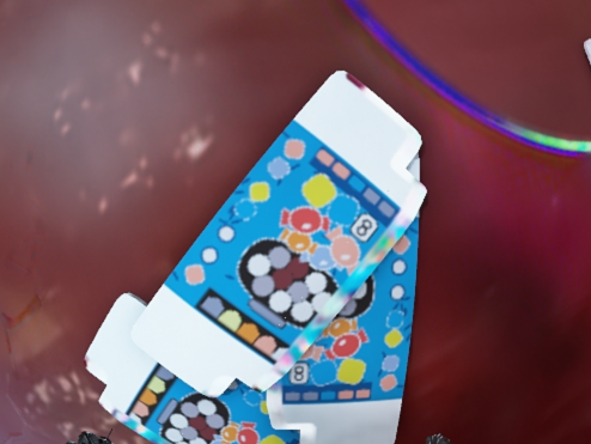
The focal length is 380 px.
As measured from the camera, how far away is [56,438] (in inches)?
5.77

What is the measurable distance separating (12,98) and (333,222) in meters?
0.156

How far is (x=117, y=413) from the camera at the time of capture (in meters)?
0.143

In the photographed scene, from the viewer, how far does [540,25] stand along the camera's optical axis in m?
0.143

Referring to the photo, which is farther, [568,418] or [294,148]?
[568,418]

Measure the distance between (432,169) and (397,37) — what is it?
0.187 ft

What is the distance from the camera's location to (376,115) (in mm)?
137

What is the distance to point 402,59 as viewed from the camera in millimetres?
141

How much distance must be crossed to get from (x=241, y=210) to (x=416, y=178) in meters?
0.069

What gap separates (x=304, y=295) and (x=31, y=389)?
0.489 feet

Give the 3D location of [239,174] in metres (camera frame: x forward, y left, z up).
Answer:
(0.142, 0.021, 0.018)

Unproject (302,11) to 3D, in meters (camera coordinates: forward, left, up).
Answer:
(0.138, -0.004, 0.087)

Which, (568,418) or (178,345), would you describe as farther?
(568,418)

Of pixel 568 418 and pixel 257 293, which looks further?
pixel 568 418

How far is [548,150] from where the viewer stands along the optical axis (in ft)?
0.485

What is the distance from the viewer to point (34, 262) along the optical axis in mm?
140

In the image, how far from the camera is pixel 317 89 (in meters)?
0.141
